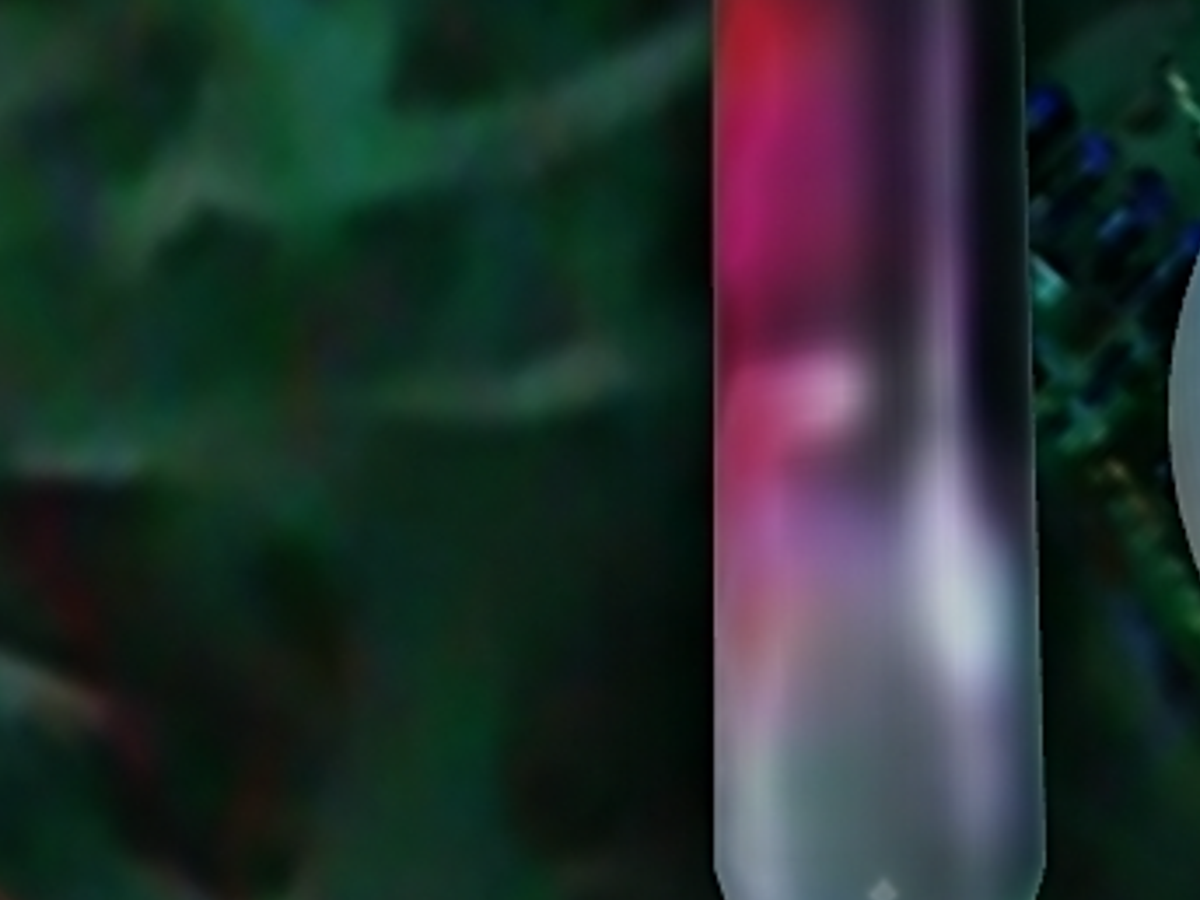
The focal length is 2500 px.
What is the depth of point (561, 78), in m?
0.155
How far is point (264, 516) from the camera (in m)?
0.150
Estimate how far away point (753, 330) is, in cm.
13.5
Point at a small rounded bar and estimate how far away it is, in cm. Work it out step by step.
Location: (876, 306)
Opposite edges: (713, 385), (1032, 385)
Apparent span = 1032 - 713 = 319 px
Real span ≈ 1.8 cm
Distance = focal length × real span / apparent span = 2500 × 1.8 / 319 = 14.1 cm
